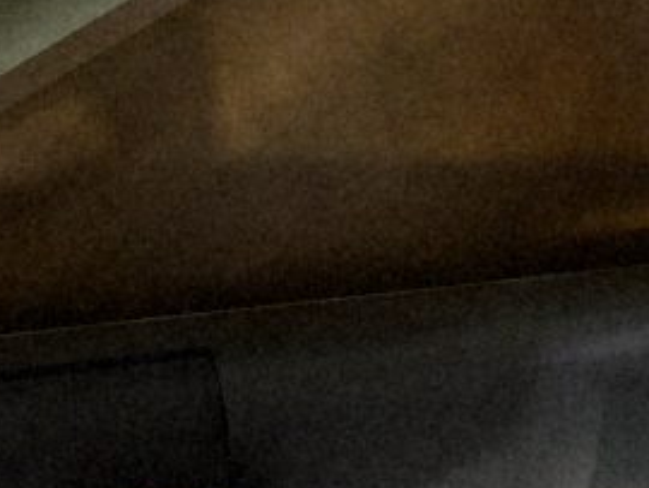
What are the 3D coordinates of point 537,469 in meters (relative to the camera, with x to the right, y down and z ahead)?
(0.032, 0.034, 0.140)

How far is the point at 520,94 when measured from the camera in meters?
0.136

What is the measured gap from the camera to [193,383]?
4.60 inches

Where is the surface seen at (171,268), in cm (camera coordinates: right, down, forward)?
(-2.1, 0.3, 12.8)

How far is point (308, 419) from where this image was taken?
11.9 centimetres

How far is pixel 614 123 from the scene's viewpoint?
144 mm

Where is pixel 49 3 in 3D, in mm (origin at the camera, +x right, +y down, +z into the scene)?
(-246, -214, 832)

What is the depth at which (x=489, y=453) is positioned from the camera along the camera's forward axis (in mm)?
134

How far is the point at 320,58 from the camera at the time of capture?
4.84 inches

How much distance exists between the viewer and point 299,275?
0.135 metres

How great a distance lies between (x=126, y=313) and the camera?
0.128 m

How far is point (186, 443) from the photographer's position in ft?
0.377
